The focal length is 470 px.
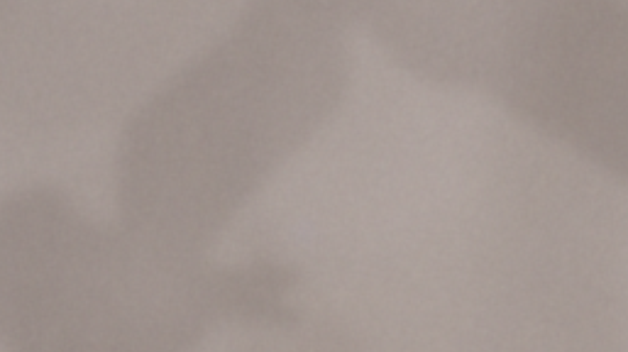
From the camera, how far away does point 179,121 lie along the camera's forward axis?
238 millimetres

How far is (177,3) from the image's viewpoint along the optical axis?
0.811ft

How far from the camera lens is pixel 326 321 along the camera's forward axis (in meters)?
0.227

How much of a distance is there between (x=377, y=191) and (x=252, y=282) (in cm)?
7.6

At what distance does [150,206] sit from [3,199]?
3.07 inches

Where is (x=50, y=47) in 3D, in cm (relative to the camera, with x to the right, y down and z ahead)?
(-14.8, -7.1, 24.0)

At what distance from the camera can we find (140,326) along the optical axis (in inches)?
8.74

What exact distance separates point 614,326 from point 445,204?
93 mm

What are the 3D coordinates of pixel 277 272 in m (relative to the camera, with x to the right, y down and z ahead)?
(-0.021, 0.047, 0.229)

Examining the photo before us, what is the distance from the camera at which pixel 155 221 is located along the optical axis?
230mm

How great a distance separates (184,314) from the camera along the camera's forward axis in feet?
0.734

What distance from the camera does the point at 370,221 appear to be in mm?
235

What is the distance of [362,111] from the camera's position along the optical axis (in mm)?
243

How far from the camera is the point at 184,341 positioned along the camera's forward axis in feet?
0.729

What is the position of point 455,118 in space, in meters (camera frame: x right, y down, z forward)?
(0.068, -0.030, 0.244)
